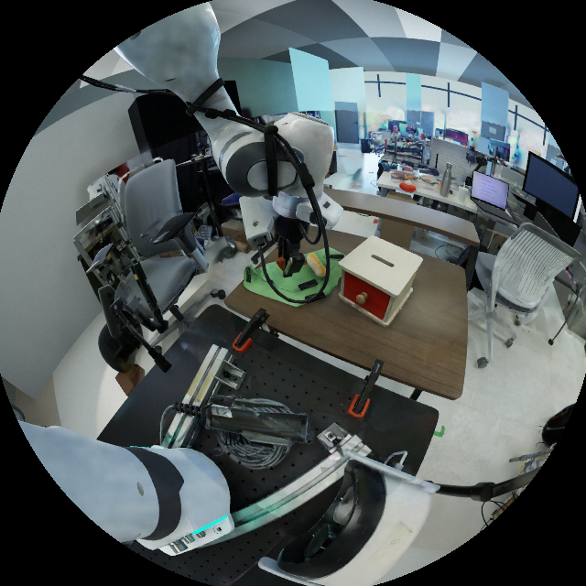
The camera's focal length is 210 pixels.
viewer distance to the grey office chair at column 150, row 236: 1070 mm
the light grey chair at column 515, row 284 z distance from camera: 598 mm
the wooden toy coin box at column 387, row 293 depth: 371 mm
